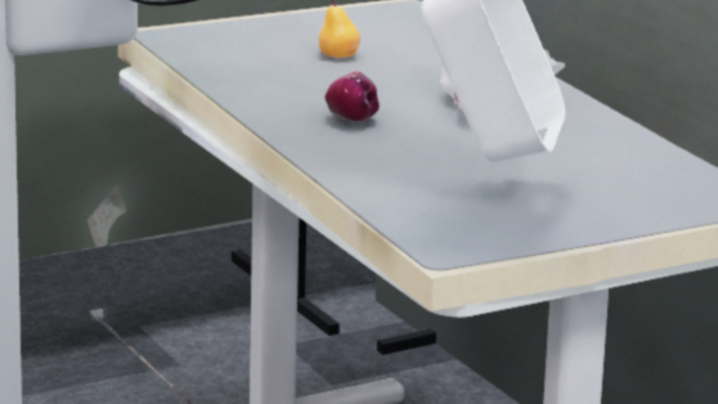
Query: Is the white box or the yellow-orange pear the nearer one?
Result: the white box
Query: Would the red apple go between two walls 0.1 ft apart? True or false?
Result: false
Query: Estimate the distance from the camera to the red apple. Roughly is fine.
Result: roughly 12 ft
